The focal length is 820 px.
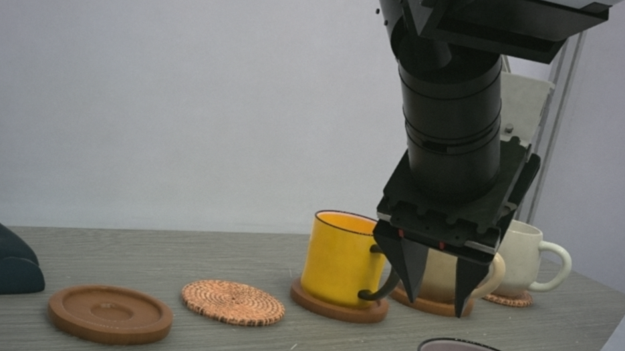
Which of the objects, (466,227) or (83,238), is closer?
(466,227)

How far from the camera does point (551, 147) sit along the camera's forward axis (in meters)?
1.429

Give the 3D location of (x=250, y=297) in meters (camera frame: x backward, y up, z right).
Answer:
(-0.836, -0.125, -0.063)

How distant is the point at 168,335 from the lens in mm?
719

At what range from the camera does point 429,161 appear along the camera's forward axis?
49.6cm

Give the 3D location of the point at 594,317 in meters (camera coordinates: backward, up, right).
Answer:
(-1.068, -0.185, 0.365)

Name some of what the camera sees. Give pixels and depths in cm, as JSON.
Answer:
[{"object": "brown coaster", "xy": [114, 311], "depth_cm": 73.4}]

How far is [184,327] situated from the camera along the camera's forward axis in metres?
0.744

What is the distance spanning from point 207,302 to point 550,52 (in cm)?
46.1

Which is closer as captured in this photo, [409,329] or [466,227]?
[466,227]

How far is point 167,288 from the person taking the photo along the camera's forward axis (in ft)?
2.725

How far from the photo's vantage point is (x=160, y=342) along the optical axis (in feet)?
2.299

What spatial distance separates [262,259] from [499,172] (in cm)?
51.1

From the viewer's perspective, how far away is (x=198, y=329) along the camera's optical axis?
0.747 metres

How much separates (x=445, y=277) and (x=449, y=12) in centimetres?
56.5

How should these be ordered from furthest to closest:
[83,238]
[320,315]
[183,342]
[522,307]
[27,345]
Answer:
[522,307], [83,238], [320,315], [183,342], [27,345]

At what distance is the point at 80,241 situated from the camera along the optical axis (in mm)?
913

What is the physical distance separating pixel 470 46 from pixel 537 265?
0.662 meters
